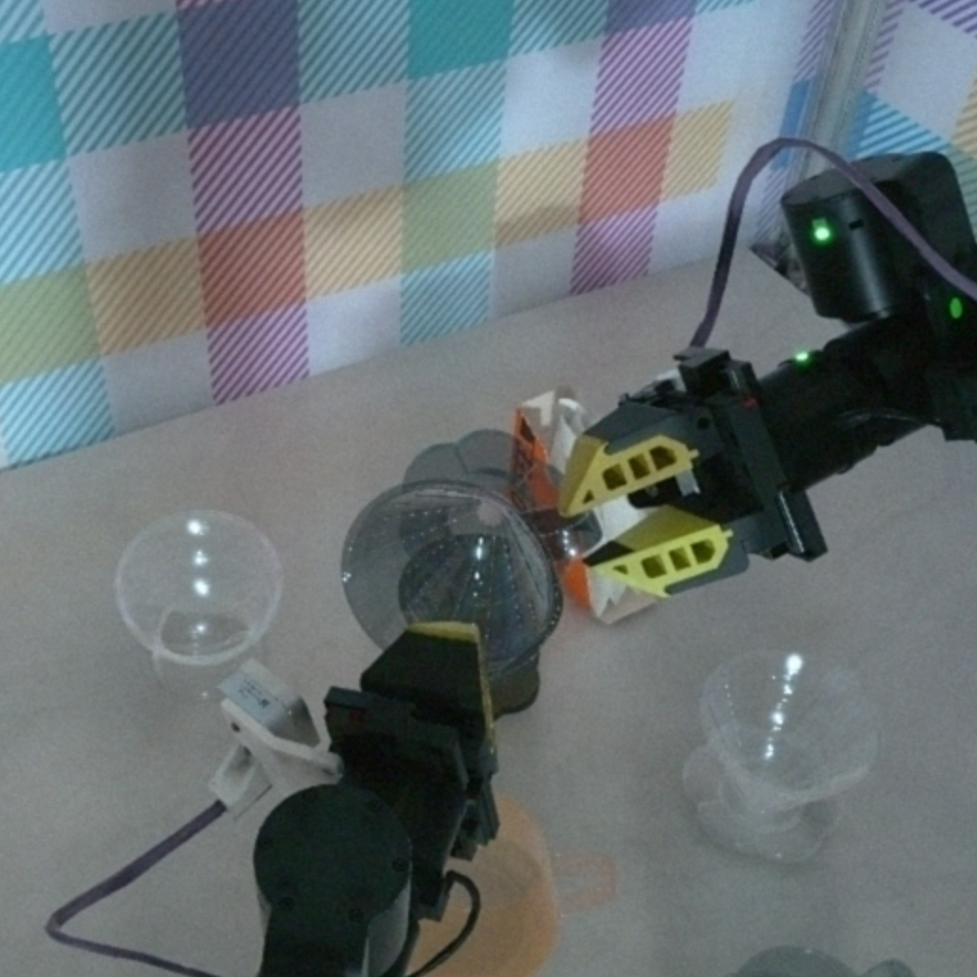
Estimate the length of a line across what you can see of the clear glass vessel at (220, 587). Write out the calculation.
Real span ≈ 10.4 cm
Edge pixels: (136, 640), (275, 554)
Span in the image = √((275 − 136)² + (640 − 554)²) = 163 px
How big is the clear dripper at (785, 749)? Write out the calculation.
Real span ≈ 12.3 cm
Edge pixels: (758, 853), (810, 657)
Span in the image = √((810 − 758)² + (853 − 657)²) = 203 px
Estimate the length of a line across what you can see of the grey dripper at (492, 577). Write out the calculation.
Real span ≈ 10.0 cm
Edge pixels: (383, 491), (553, 625)
Span in the image = √((553 − 383)² + (625 − 491)²) = 216 px
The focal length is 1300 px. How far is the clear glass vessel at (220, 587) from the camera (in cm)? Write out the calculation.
Distance from the camera = focal length × real span ÷ span in the image = 1300 × 10.4 ÷ 163 = 82.9 cm
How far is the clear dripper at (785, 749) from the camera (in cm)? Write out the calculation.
Distance from the camera = focal length × real span ÷ span in the image = 1300 × 12.3 ÷ 203 = 78.8 cm
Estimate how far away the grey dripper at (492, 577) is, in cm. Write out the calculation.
Distance from the camera = focal length × real span ÷ span in the image = 1300 × 10.0 ÷ 216 = 60.2 cm
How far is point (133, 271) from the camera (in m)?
0.979
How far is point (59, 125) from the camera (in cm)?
87.7
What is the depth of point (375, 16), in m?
0.928
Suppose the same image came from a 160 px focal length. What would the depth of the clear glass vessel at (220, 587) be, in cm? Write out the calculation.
Distance from the camera = focal length × real span ÷ span in the image = 160 × 10.4 ÷ 163 = 10.2 cm
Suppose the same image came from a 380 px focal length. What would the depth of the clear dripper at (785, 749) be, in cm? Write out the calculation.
Distance from the camera = focal length × real span ÷ span in the image = 380 × 12.3 ÷ 203 = 23.0 cm
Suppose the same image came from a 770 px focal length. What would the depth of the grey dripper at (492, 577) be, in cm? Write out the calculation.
Distance from the camera = focal length × real span ÷ span in the image = 770 × 10.0 ÷ 216 = 35.6 cm
